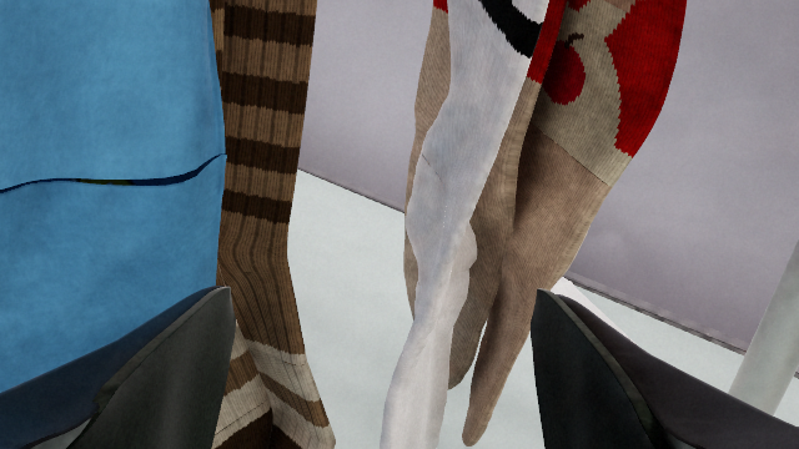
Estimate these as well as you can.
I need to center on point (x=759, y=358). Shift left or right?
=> right
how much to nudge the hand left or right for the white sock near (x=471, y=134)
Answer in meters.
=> right by 0.019 m
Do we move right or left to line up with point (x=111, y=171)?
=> left
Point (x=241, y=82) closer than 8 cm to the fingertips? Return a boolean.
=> false
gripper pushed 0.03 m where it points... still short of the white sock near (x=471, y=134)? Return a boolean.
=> true
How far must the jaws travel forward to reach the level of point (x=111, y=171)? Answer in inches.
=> 2.3 in
